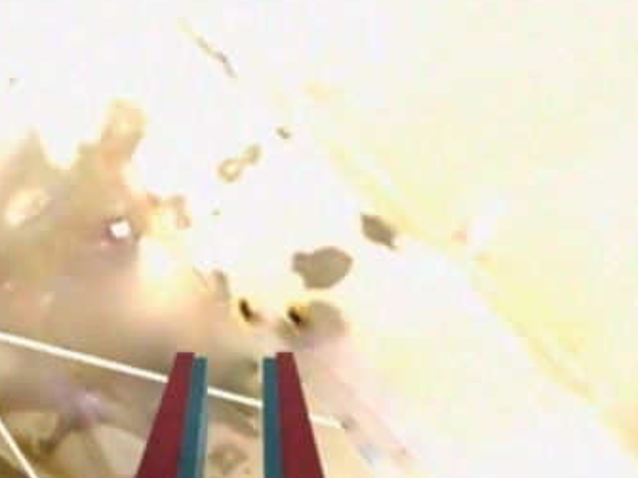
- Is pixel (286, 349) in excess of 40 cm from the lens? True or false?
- false
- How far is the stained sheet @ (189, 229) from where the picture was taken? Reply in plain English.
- Around 21.6 cm.
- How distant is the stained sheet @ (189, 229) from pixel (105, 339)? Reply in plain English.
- approx 4.1 cm
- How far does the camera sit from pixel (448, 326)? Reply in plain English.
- It's roughly 23.7 cm from the lens.
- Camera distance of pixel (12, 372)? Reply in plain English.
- 22.3 cm or so.
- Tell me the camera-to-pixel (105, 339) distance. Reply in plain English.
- Its depth is about 22.3 cm.
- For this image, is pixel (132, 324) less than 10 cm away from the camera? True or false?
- false
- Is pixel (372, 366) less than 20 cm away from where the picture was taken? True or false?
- false
